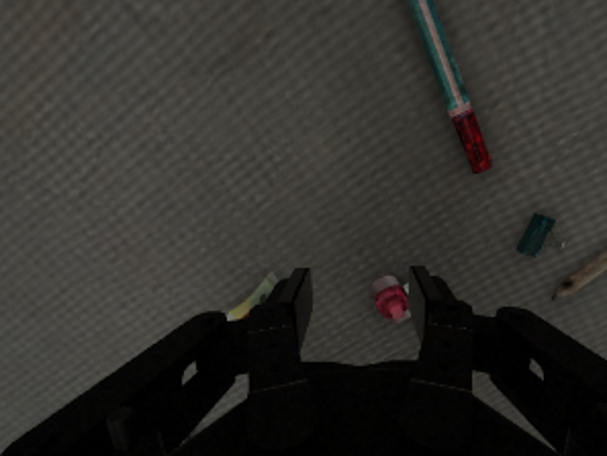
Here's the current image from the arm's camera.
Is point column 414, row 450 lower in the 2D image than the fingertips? Yes.
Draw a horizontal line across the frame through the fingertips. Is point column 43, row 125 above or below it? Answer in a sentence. In the frame, point column 43, row 125 is above the fingertips.
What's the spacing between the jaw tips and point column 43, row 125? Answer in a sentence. The distance separating point column 43, row 125 from the fingertips is 0.289 meters.
